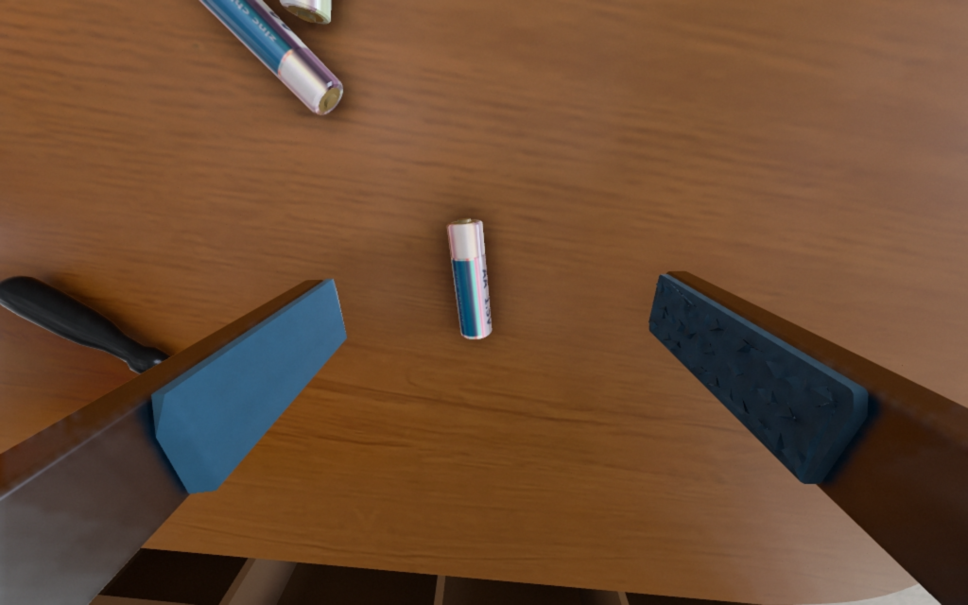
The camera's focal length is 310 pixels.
(1) How far must I translate sideways so my jaws align with the black handled screwdriver? Give it in centimetres.
Solution: For the black handled screwdriver: 18.2 cm to the left.
(2) In the photo, does the blue battery @ (461, 246) appear to the left of the hand? Yes or no?
Solution: Yes.
(3) Is the surface at (453, 251) within 3 cm of the gripper's line of approach? Yes or no?
Solution: Yes.
(4) vertical gripper-frame offset to the black handled screwdriver? Give it in centimetres.
Solution: A correction of 2.4 cm down.
(5) Move the jaws to point at the surface at (237, 0): how far each way? Give it in centimetres.
Solution: Needs 7.7 cm to the left and 8.5 cm up to point at the surface at (237, 0).
